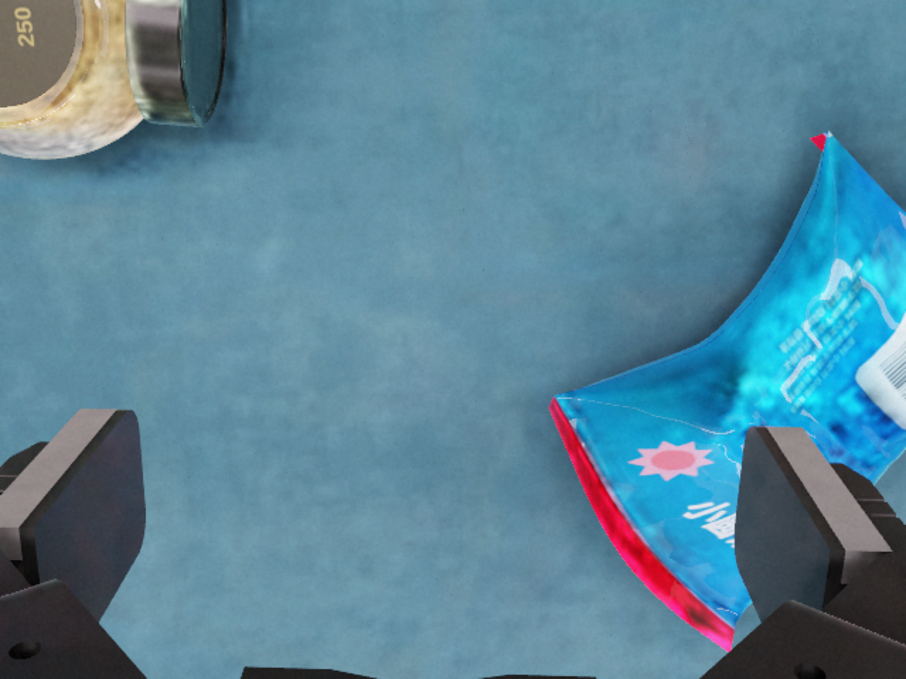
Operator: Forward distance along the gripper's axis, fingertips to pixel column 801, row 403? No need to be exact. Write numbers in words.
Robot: Twenty-one centimetres.
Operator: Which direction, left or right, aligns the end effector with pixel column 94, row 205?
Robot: Left.
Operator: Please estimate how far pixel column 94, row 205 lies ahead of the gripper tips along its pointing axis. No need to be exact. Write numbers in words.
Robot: Twenty-eight centimetres.
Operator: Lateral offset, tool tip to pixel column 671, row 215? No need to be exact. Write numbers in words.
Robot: Eight centimetres right.
